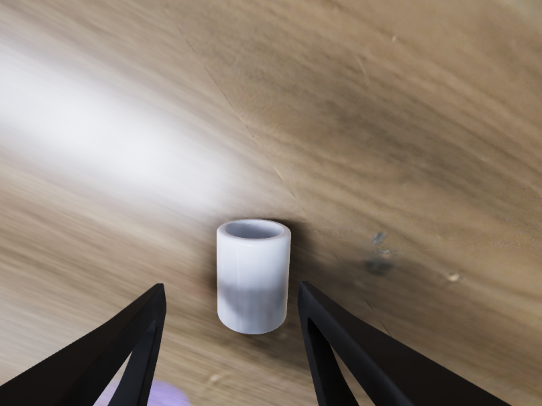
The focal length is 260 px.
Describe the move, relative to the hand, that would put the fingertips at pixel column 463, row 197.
right 4.7in, up 1.2in, forward 1.2in
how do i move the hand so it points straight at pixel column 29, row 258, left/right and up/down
left 4.1in, up 0.0in
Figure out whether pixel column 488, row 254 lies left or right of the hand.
right
